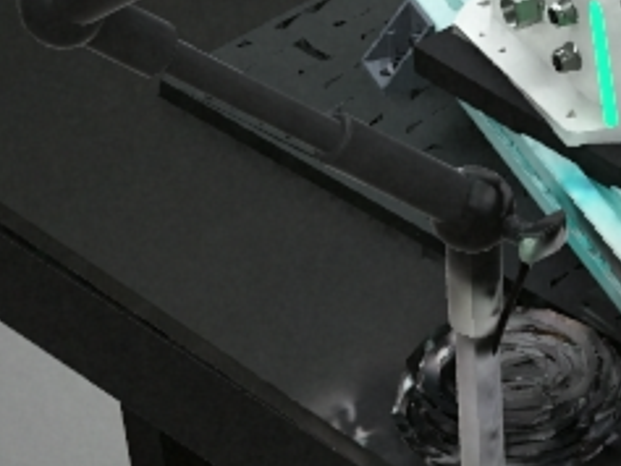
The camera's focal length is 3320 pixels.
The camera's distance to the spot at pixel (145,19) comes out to 1.4 m.
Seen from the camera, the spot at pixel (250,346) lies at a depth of 1.8 m.
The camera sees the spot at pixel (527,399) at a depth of 1.7 m.
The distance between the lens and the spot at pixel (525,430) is 1.7 m.
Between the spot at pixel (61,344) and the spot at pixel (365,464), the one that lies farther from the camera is the spot at pixel (61,344).
